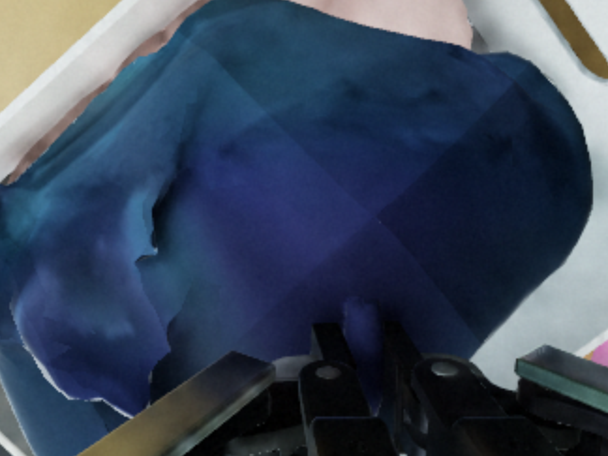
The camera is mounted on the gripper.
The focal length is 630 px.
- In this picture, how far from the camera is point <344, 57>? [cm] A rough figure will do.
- About 16cm.
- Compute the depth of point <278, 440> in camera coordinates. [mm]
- About 118mm.
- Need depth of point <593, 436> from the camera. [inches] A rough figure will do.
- About 5in.
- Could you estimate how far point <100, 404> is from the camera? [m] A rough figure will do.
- About 0.16m.
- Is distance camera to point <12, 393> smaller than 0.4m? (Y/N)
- Y.
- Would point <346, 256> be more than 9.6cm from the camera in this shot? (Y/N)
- Y.
